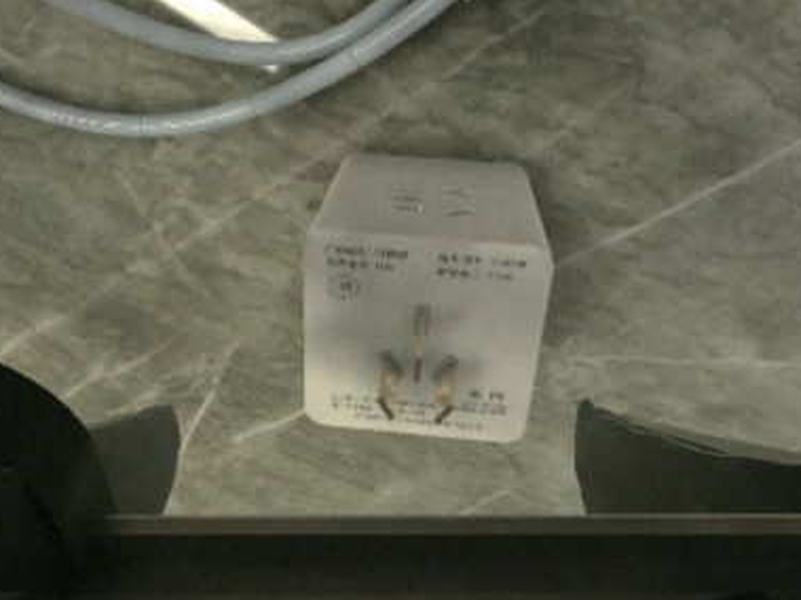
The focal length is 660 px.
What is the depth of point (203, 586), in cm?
2.2
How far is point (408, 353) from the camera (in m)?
0.169
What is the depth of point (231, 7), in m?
0.194
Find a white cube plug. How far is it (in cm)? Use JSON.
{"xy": [455, 339], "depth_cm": 16.6}
